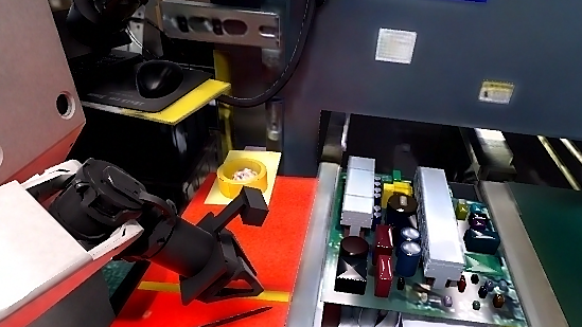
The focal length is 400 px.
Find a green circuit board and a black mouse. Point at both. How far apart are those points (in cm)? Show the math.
Green circuit board: pixel (383, 262), depth ≈ 63.1 cm
Black mouse: pixel (155, 85), depth ≈ 59.9 cm
Difference across the image ≈ 44.2 cm
Depth difference = 63.1 − 59.9 = 3.2 cm
Total distance = √(difference across the image² + depth difference²) = √(44.2² + 3.2²) = 44.3 cm
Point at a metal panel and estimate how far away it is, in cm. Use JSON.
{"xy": [258, 31], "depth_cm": 76.1}
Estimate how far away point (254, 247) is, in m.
0.688
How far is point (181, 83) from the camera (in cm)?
65.9
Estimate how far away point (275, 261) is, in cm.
66.1
